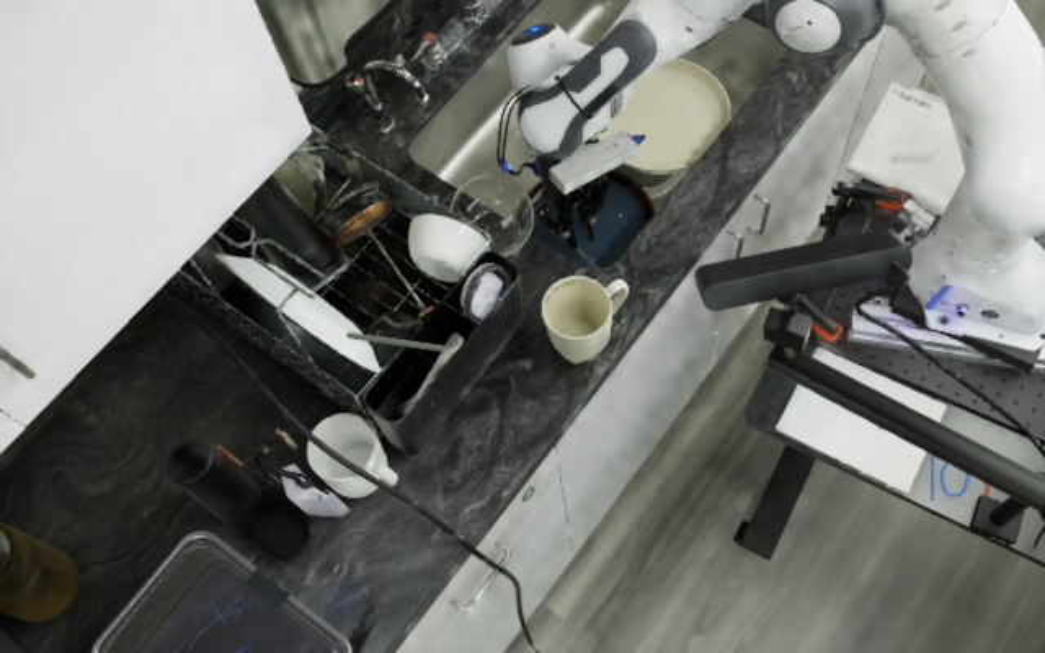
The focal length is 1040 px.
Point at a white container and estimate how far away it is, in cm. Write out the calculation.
Location: (426, 239)
Endpoints: (409, 231), (470, 261)
Apparent size = sqrt((470 - 409)^2 + (261 - 231)^2) = 68 px
Real size ≈ 9.1 cm
Distance from the camera = focal length * real size / apparent size = 1040 * 9.1 / 68 = 139.2 cm
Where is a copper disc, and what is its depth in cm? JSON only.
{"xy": [360, 206], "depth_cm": 137.0}
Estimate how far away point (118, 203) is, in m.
0.911
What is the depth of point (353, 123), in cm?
165.3
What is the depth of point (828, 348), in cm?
155.0
